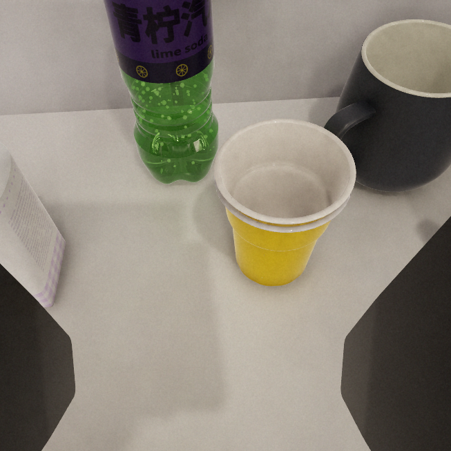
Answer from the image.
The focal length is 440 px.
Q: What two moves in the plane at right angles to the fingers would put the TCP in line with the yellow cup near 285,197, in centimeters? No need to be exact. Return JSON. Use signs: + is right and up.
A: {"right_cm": 5, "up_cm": 1}
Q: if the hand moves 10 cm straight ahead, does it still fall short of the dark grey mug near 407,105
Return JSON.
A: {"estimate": true}
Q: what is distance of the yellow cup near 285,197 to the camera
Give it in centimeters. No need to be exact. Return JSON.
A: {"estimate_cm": 29}
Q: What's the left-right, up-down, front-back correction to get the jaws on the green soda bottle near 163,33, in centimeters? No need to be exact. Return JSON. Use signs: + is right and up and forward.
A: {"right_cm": -3, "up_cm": 10, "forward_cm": 18}
